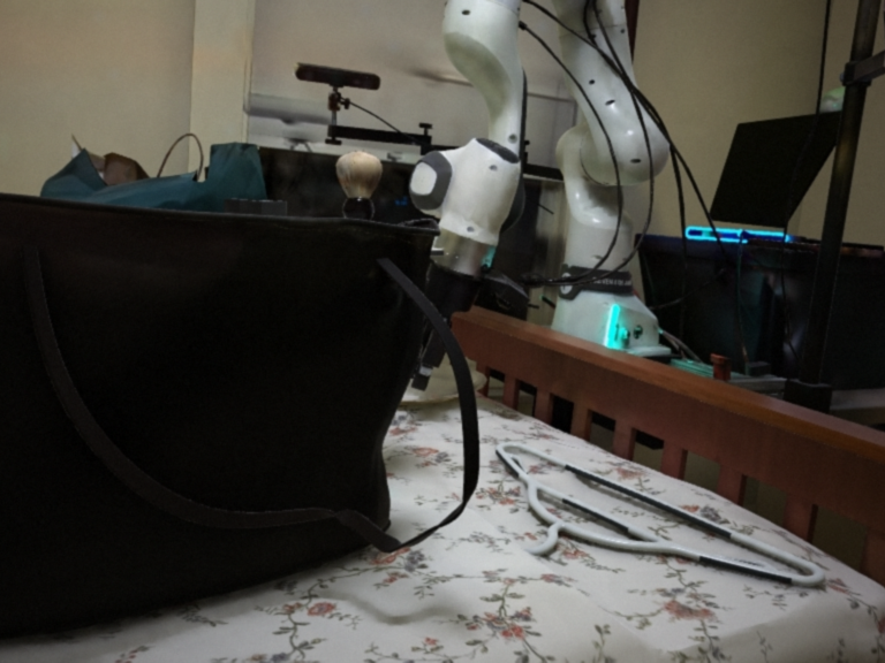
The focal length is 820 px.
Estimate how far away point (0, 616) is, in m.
0.552
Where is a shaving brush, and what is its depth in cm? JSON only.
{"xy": [363, 180], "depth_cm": 95.3}
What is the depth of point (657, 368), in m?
1.111
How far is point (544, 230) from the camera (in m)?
2.366
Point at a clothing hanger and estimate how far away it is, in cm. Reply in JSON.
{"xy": [690, 517], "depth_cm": 85.9}
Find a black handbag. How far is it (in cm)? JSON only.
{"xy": [113, 348], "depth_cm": 54.4}
